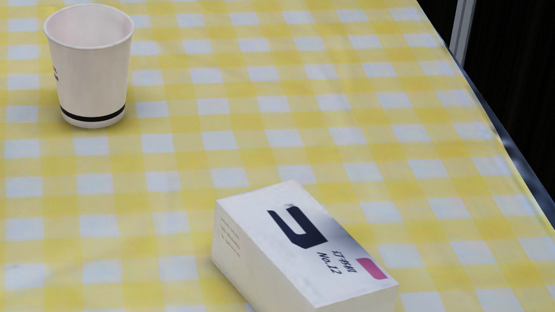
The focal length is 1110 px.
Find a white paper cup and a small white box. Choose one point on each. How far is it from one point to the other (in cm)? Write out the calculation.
White paper cup: at (95, 39), depth ≈ 95.5 cm
Small white box: at (301, 296), depth ≈ 70.6 cm
Offset in the image plane ≈ 26.5 cm
Depth offset = 95.5 - 70.6 = 24.9 cm
Total distance = sqrt(offset in the image plane^2 + depth offset^2) = sqrt(26.5^2 + 24.9^2) = 36.4 cm
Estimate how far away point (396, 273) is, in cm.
80.6
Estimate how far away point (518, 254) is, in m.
0.827
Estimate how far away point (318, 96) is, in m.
0.995
